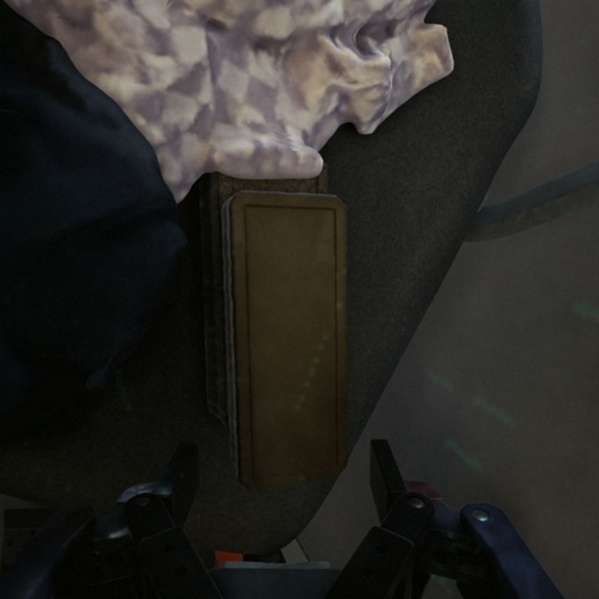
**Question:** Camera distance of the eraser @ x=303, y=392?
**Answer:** 18.6 centimetres, roughly.

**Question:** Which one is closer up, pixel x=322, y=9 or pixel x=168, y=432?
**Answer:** Pixel x=322, y=9.

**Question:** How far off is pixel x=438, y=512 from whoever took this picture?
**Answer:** 14.0 centimetres.

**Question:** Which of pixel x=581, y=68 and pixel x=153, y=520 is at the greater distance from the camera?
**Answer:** Pixel x=581, y=68, it's more distant.

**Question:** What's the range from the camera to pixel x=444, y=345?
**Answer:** 57.0 centimetres from the camera.

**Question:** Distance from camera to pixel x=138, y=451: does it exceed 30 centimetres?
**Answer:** no

